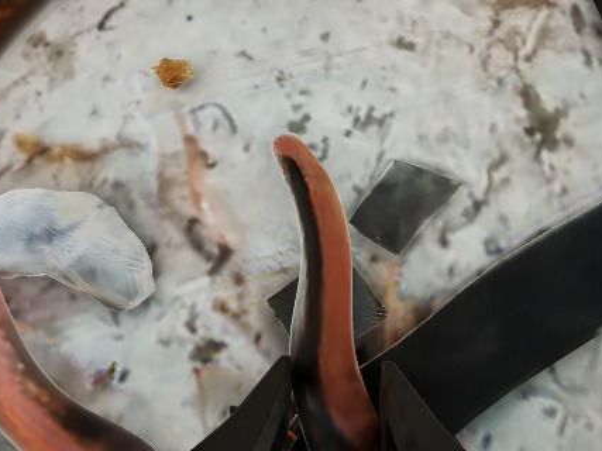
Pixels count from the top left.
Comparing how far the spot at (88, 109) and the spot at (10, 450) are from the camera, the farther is the spot at (88, 109).
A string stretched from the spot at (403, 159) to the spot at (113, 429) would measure 14 cm.
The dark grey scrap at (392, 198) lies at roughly 15 cm from the camera.
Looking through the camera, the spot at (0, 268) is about 15 cm away.
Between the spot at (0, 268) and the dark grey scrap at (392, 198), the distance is 15 cm.
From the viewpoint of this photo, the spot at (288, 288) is 14 cm away.
